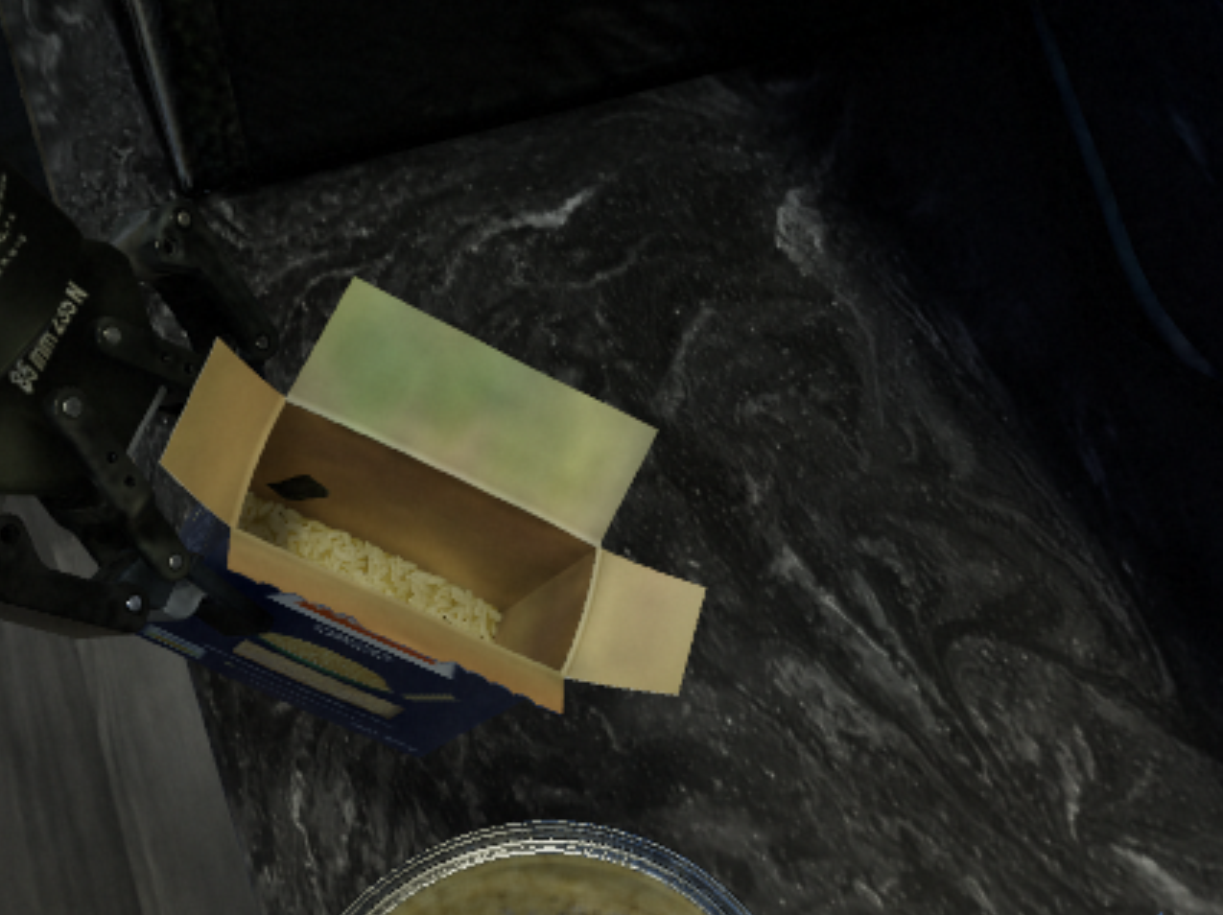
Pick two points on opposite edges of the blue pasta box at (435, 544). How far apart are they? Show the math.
True size ≈ 16.9 cm
Opposite edges: (175, 424), (687, 660)
Size in the image = √((687 - 175)² + (660 - 424)²) = 564 px
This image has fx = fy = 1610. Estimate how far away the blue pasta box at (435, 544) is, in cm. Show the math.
Depth = focal length × true size / size in the image = 1610 × 16.9 / 564 = 48.2 cm
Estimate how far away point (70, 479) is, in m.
0.453
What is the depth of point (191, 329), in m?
0.519
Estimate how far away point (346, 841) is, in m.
0.648
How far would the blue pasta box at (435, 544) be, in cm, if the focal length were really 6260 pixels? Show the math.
Depth = focal length × true size / size in the image = 6260 × 16.9 / 564 = 187.6 cm
